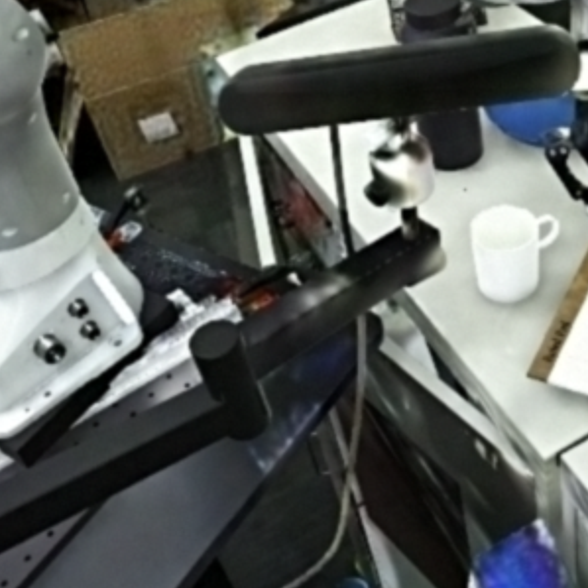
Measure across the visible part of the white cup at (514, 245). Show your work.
Actual span: about 10.1 cm
Edge pixels: (514, 206), (514, 300)
Apparent span = 300 - 206 = 94 px
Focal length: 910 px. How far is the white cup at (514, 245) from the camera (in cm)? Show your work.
Distance from the camera = focal length * actual span / apparent span = 910 * 10.1 / 94 = 97.8 cm
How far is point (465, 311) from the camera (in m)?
0.98
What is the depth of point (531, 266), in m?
0.96
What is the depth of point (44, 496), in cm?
41.4
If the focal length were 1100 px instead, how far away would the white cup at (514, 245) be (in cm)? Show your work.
Distance from the camera = focal length * actual span / apparent span = 1100 * 10.1 / 94 = 118.2 cm
